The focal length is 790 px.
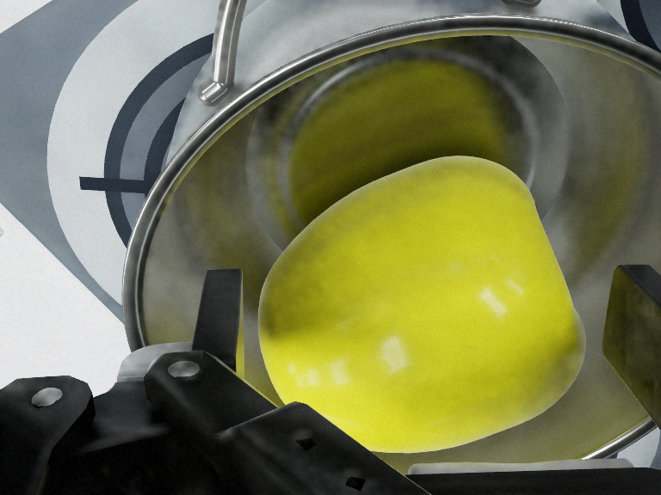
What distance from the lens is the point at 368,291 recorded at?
154 millimetres

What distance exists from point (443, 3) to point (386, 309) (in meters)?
0.058

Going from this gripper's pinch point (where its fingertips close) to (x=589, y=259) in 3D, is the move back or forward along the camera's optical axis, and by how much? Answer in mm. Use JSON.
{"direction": "forward", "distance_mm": 32}

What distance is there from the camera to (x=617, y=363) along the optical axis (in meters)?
0.163

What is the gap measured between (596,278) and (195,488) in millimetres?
126

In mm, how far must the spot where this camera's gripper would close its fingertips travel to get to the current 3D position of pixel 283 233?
45

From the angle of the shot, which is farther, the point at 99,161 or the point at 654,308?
the point at 99,161

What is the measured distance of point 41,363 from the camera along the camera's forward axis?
0.229 metres

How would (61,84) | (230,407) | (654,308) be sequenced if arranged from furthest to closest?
(61,84), (654,308), (230,407)

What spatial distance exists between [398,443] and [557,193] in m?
0.079

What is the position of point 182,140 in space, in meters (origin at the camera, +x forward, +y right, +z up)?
(0.143, -0.027, 0.019)

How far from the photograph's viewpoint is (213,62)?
0.424 ft

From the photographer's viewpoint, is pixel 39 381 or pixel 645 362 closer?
pixel 39 381

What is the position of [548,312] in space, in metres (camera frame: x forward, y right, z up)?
(0.152, 0.042, -0.013)

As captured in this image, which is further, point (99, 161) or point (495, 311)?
point (99, 161)

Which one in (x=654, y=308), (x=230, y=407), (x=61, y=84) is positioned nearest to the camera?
(x=230, y=407)

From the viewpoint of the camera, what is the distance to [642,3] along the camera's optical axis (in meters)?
0.172

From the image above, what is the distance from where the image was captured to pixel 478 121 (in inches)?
7.30

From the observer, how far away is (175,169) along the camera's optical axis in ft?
0.414

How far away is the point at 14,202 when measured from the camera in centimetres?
19.5

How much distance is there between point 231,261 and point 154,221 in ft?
0.236

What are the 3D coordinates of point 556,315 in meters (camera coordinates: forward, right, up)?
(0.153, 0.044, -0.013)

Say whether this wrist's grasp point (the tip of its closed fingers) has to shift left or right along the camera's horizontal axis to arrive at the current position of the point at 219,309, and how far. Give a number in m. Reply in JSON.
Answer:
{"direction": "left", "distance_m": 0.040}

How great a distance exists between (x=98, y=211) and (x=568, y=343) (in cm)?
11.7

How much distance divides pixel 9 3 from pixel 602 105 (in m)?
0.134

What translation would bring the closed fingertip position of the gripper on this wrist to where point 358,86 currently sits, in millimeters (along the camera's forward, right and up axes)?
(4, -14, 46)

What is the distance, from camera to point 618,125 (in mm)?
186
